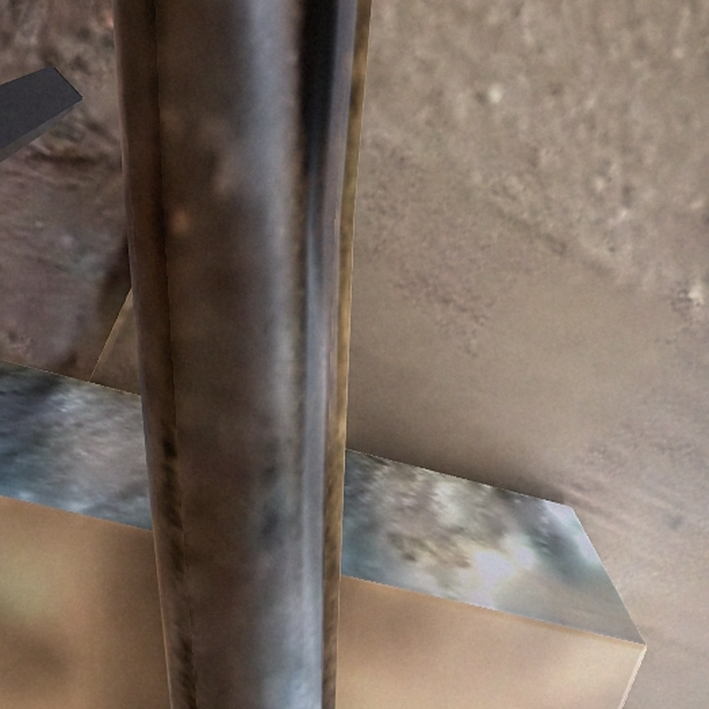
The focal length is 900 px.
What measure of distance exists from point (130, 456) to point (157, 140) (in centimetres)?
7.6

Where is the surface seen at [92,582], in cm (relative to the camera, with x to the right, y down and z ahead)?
(-4.5, 3.9, 15.5)

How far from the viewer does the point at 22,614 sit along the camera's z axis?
0.512 feet

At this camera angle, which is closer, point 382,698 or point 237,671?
point 237,671

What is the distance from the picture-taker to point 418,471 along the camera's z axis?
0.205m

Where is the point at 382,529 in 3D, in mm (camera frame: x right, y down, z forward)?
(5, 34, 177)

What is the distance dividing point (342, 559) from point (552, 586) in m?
0.045

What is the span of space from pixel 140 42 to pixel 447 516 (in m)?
0.117

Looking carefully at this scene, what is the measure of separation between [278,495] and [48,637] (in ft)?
0.193

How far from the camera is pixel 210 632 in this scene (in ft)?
0.463

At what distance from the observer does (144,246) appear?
0.121 m

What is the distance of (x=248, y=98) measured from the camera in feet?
0.361

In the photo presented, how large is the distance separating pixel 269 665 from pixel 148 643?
1.17 inches

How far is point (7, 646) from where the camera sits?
15.8 cm

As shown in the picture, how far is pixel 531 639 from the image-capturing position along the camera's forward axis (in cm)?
16.7

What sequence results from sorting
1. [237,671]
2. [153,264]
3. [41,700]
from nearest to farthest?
[153,264] < [237,671] < [41,700]

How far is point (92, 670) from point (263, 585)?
4.7 centimetres

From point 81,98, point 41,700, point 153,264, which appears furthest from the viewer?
point 81,98

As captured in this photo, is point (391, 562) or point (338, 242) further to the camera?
point (391, 562)

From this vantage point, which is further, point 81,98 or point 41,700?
point 81,98

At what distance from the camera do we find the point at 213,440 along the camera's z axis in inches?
5.04

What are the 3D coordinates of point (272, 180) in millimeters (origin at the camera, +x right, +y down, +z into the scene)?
(-10, -22, 114)

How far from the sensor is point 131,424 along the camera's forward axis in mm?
183
